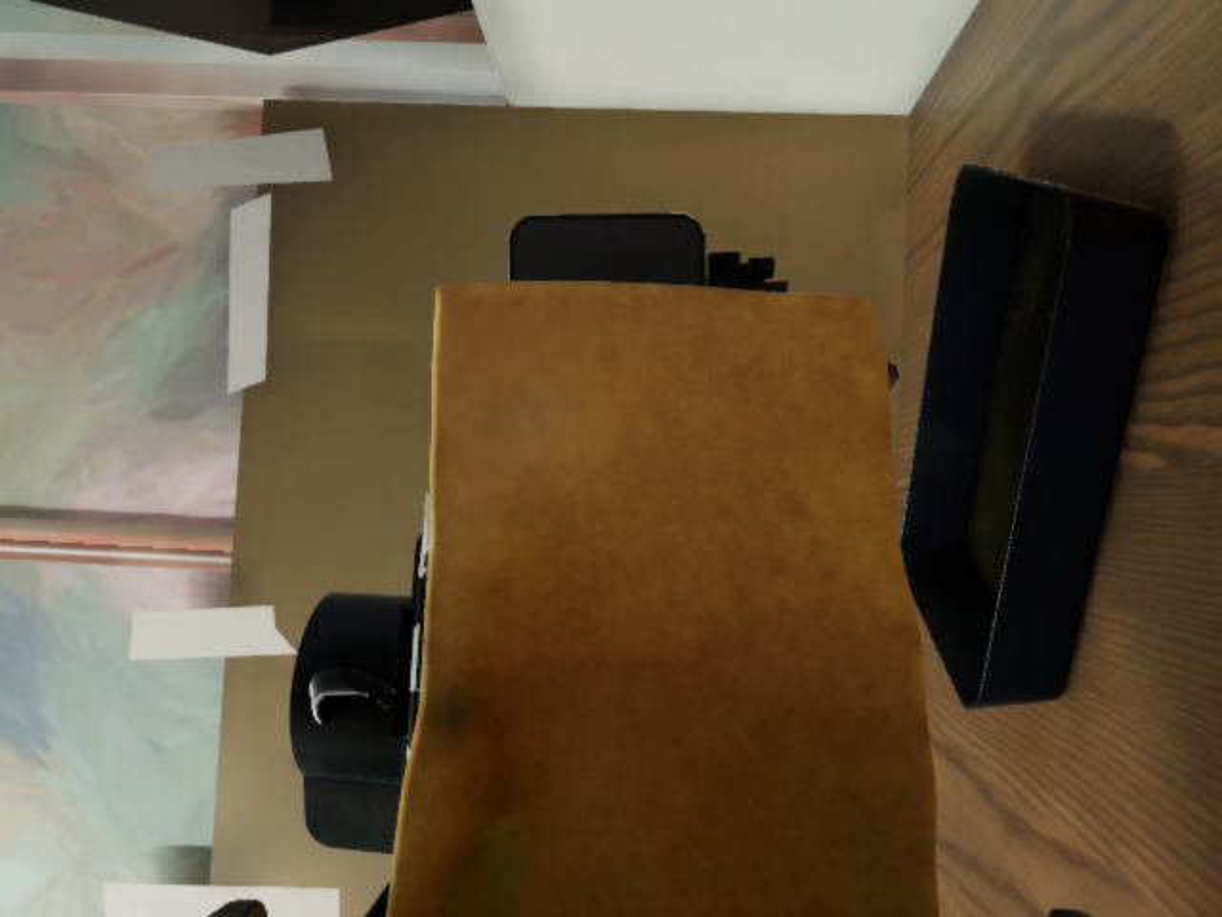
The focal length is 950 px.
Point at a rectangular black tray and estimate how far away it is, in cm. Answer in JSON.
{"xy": [986, 577], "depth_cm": 59.2}
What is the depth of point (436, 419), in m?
0.114
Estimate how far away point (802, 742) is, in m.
0.095
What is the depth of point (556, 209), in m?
0.888
